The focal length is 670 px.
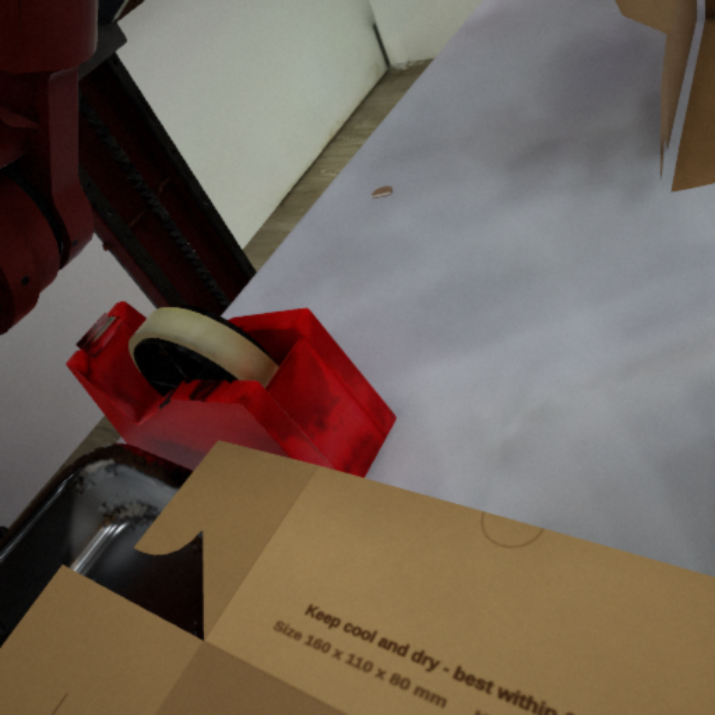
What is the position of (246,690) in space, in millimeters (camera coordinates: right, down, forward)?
(-34, 102, 205)

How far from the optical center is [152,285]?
0.86 meters

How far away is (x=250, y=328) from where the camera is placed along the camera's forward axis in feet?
1.06

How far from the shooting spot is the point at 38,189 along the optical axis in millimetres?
282

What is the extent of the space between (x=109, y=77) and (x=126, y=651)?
72.2cm

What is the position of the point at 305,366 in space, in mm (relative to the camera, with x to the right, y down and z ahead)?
(-24, 4, 306)

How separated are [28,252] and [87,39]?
8.4cm

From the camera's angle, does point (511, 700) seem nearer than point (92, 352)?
Yes

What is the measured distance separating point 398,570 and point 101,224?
701mm

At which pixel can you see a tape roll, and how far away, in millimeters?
[200, 338], 291 millimeters

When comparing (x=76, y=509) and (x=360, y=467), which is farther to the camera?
(x=76, y=509)

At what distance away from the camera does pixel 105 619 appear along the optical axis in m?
0.24

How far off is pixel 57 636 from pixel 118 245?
65.5 centimetres

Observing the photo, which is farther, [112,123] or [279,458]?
[112,123]

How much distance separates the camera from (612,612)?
7.38 inches

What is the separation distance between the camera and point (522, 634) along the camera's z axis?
0.19 meters

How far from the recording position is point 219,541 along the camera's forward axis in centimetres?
25.3

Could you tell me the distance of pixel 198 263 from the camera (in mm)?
906
